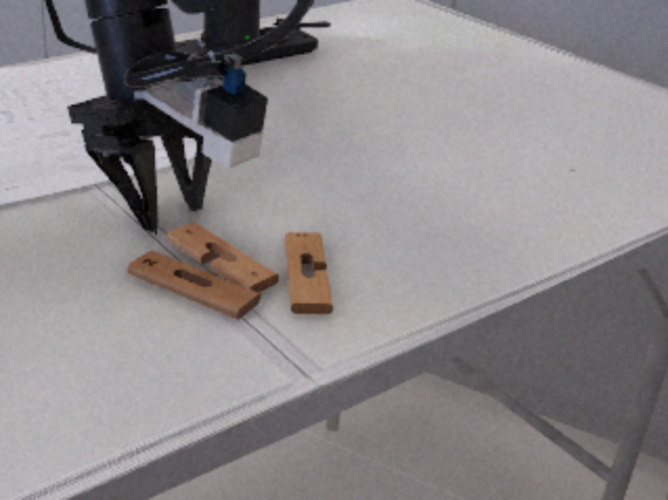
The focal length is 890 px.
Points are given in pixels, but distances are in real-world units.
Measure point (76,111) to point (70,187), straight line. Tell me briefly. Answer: Estimated: 0.103 metres.
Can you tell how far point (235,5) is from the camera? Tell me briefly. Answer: Point (235,5) sits about 0.950 metres away.
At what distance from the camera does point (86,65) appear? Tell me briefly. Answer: I'd say 0.939 metres.
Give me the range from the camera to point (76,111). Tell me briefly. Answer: Depth: 0.619 metres.
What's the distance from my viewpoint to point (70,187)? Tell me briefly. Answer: About 0.705 metres from the camera.
